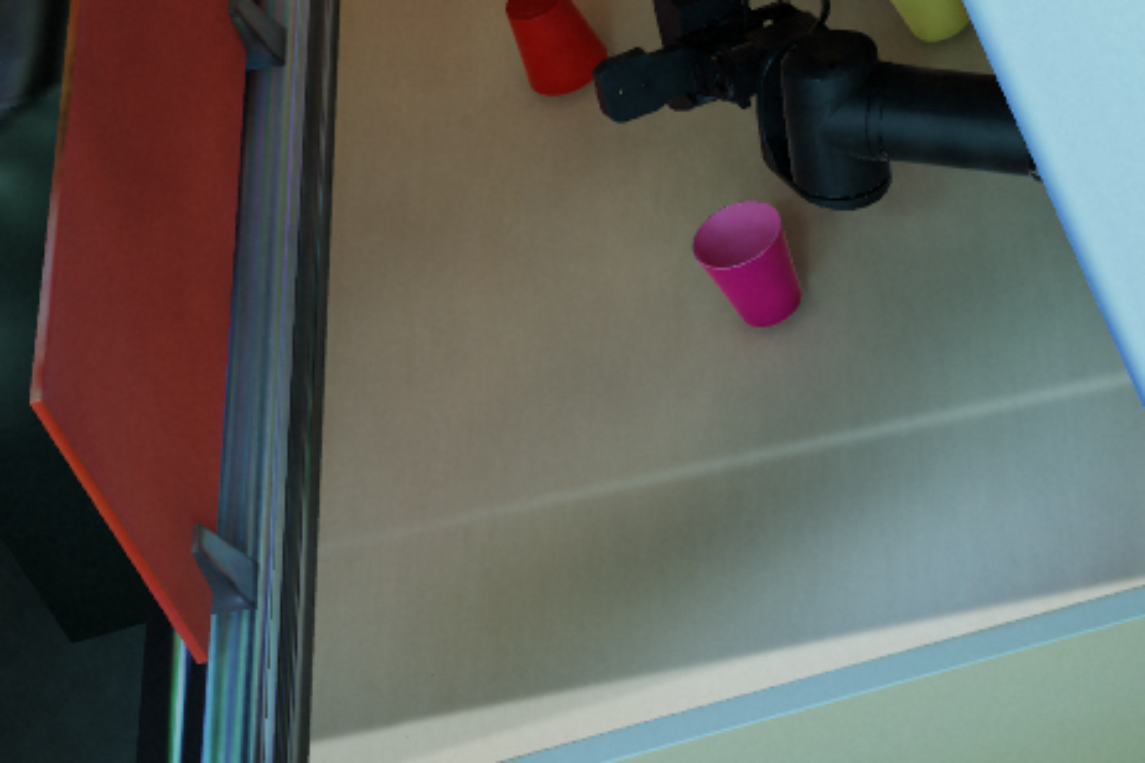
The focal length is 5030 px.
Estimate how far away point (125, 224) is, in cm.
409.5
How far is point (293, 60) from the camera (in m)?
4.566
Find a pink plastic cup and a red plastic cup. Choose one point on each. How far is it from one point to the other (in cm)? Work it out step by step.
Pink plastic cup: pixel (772, 286), depth ~ 409.0 cm
Red plastic cup: pixel (551, 33), depth ~ 442.0 cm
Offset in the image plane ~ 27.6 cm
Depth offset = 442.0 - 409.0 = 33.0 cm
Distance = sqrt(offset in the image plane**2 + depth offset**2) = sqrt(27.6**2 + 33.0**2) = 43.0 cm
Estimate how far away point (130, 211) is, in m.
4.116
